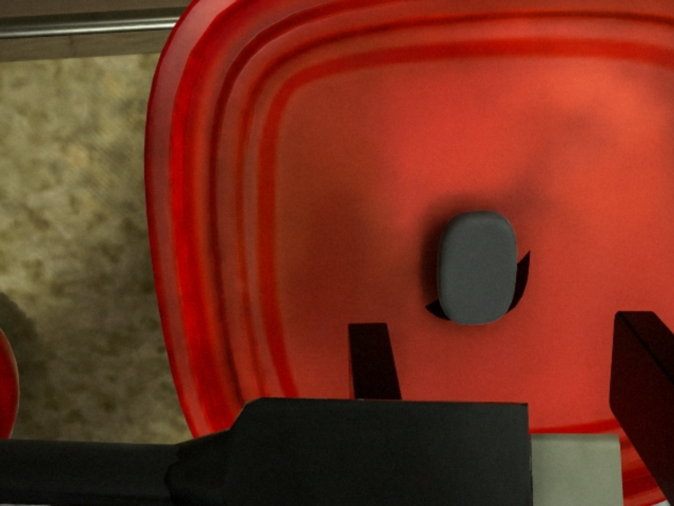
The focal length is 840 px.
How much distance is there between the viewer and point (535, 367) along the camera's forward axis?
220 millimetres

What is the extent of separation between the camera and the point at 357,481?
6.5 cm

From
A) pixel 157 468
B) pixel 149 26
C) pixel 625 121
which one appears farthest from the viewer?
pixel 149 26

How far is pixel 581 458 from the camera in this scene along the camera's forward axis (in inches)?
2.56

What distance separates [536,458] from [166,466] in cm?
2.9

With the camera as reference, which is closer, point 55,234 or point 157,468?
point 157,468

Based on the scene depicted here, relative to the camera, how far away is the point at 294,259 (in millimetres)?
204

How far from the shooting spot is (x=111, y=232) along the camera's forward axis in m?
0.262

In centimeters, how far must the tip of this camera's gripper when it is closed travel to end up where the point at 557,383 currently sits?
6.3

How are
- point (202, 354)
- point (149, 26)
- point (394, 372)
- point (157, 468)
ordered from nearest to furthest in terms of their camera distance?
point (157, 468)
point (394, 372)
point (202, 354)
point (149, 26)

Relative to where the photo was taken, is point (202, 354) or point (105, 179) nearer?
point (202, 354)

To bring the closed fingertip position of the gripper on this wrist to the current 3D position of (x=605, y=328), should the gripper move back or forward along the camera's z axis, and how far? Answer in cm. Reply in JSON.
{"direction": "forward", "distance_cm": 4.9}

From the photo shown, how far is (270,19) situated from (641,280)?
0.110m

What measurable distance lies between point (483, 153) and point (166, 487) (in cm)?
14.2

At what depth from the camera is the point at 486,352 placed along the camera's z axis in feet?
0.714

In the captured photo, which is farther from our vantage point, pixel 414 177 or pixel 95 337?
pixel 95 337

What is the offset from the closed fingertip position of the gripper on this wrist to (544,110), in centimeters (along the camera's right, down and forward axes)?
(1.5, -5.4, 2.4)

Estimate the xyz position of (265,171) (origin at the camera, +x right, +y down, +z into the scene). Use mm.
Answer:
(-16, -19, 195)

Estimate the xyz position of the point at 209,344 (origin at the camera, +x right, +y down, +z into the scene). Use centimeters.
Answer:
(-3.3, 2.3, 21.5)

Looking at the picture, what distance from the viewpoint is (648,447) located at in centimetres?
14.7

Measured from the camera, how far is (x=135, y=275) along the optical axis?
268 millimetres

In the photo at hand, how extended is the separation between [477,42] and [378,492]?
0.453 feet

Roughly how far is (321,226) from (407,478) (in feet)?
0.454

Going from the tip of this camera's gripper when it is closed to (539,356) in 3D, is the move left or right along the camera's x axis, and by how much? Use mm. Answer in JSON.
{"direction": "right", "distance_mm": 21}

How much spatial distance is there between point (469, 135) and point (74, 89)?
11.9 centimetres

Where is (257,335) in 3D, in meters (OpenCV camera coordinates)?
(-0.020, 0.021, 0.213)

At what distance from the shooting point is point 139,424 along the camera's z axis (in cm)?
29.2
